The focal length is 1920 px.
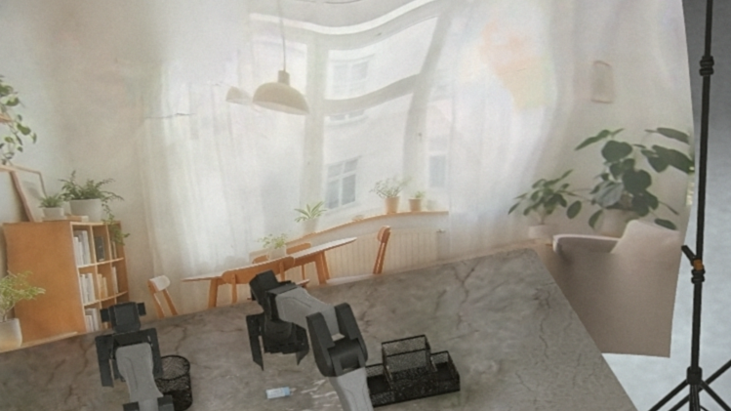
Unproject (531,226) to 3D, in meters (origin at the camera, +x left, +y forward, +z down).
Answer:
(-0.405, 4.684, 0.052)

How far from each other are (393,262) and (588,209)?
491 millimetres

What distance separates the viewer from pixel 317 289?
4.626 m

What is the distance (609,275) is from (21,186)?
147.4cm

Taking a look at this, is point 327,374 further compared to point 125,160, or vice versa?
point 125,160

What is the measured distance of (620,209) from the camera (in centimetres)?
463.6

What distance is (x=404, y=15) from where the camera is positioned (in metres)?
4.169

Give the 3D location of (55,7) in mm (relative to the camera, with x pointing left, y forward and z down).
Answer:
(644, 3997, -412)

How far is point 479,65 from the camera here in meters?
4.336

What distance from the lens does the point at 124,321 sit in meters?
3.766

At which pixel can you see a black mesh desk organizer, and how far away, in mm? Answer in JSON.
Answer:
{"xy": [400, 387], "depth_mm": 4280}

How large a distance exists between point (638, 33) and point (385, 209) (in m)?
0.742

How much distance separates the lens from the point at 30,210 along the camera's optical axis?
426.9 centimetres

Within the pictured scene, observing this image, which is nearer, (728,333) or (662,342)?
(662,342)

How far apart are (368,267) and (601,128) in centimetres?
66.0

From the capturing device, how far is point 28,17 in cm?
399.7

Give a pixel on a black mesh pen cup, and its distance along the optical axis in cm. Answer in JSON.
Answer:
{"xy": [181, 395], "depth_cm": 422.8}

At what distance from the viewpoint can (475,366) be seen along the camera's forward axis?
4.335m

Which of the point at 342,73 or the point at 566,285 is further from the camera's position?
the point at 566,285
